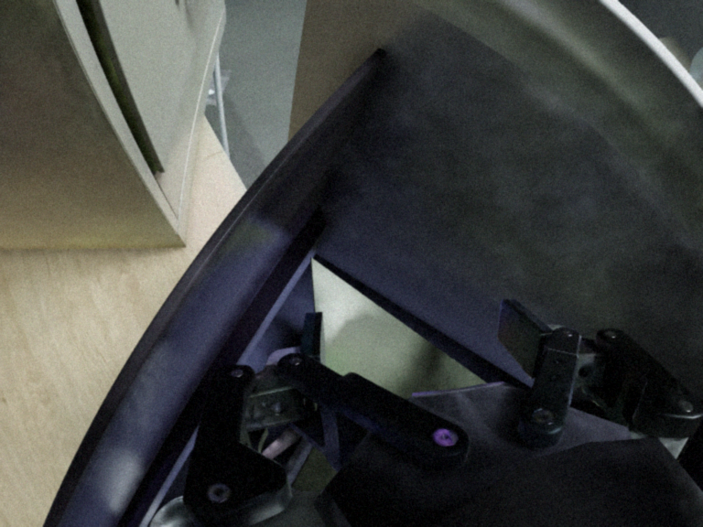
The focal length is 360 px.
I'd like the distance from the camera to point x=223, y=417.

8.5 cm

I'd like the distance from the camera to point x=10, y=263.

29.5 cm

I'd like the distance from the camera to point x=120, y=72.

14.1 cm

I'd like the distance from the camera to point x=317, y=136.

10.1 cm

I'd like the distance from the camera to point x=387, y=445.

7.9 cm

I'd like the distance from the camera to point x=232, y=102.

143.0 cm

